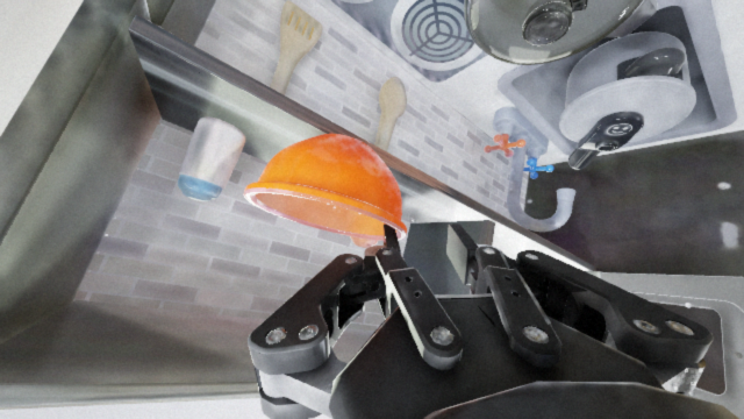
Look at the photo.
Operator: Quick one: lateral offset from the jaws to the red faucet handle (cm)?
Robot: Right by 17.5 centimetres.
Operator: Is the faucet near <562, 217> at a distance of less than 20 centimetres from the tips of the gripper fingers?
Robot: No.
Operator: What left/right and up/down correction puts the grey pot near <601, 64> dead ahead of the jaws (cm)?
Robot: Right by 25.8 centimetres and up by 14.1 centimetres.
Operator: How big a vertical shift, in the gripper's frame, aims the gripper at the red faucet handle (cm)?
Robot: Up by 5.0 centimetres.
